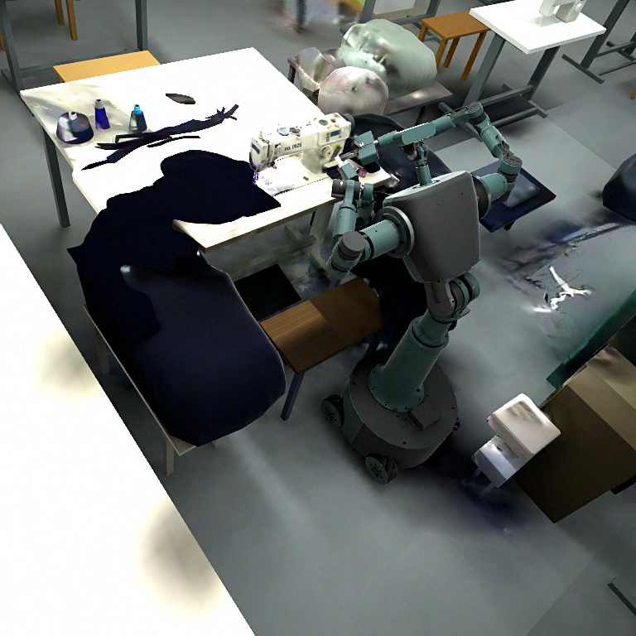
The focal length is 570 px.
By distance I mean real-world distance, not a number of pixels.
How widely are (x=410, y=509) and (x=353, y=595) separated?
0.44 m

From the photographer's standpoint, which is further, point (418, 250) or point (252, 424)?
point (252, 424)

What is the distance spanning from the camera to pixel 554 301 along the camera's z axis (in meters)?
3.40

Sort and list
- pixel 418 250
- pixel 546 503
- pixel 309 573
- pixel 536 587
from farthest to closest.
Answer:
pixel 546 503
pixel 536 587
pixel 309 573
pixel 418 250

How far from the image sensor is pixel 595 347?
270.7cm

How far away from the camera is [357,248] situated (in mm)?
1628

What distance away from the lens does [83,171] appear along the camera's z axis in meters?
2.18

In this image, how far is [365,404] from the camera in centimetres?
238.4

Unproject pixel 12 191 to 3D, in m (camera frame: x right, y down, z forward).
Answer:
(-1.644, -0.679, 3.054)

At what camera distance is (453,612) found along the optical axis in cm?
221.7

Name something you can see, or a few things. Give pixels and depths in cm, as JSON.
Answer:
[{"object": "white sewing machine", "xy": [266, 179], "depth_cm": 237.0}, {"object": "large black fabric", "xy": [137, 225], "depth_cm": 207.0}]

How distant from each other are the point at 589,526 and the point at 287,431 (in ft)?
4.67

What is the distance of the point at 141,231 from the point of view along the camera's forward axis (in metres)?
2.06

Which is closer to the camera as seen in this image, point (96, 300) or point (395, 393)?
point (96, 300)

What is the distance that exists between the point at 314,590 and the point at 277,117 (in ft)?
6.70

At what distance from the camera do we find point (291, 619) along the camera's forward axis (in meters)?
2.08

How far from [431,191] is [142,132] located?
4.327 feet

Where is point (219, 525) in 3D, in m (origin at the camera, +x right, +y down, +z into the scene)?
(-0.386, 0.816, 2.235)
